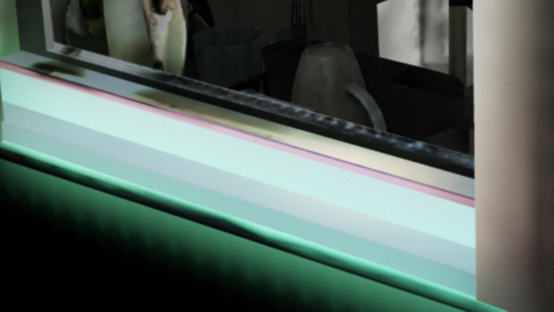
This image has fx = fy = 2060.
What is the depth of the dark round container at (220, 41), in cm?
256.8
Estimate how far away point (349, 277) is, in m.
1.701
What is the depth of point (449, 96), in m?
2.324
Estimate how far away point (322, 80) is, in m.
2.319
